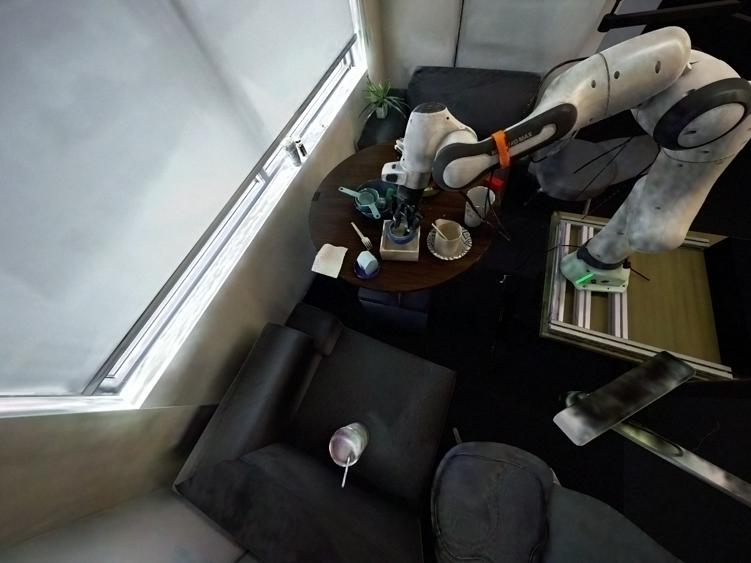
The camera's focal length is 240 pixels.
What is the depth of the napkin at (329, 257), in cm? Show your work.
Real span ≈ 11.7 cm
Edges: (324, 274), (334, 246)
Span in the image = √((334 - 324)² + (274 - 246)²) = 30 px
Depth = focal length · real span / span in the image = 240 · 11.7 / 30 = 93.6 cm
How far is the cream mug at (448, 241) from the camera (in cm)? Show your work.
Real span ≈ 12.1 cm
Edges: (448, 256), (449, 220)
Span in the image = √((449 - 448)² + (256 - 220)²) = 36 px
Depth = focal length · real span / span in the image = 240 · 12.1 / 36 = 80.7 cm
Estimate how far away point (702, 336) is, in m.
0.835
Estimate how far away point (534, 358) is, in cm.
158.6
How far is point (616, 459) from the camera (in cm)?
132.6
